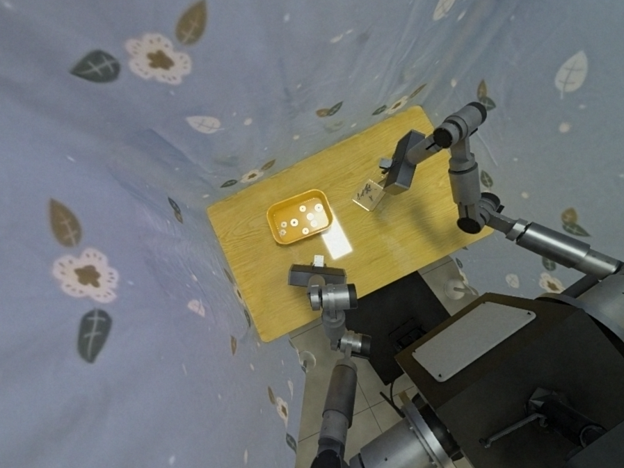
(1) Which of these two is further from the camera: point (316, 416), the small clear plastic container at pixel (371, 179)? Answer in a sentence.
Solution: Comparing point (316, 416) with the small clear plastic container at pixel (371, 179), the object at greater depth is point (316, 416).
(2) What's the camera depth reading for the yellow plastic tray at pixel (314, 198)? Roughly is fine. Answer in a sentence.
Solution: In camera coordinates, the yellow plastic tray at pixel (314, 198) has a depth of 39 inches.
(3) camera to point (461, 365) distance pls
Roughly is fine. Answer in a sentence.
Solution: The z-distance from the camera to point (461, 365) is 17 inches.
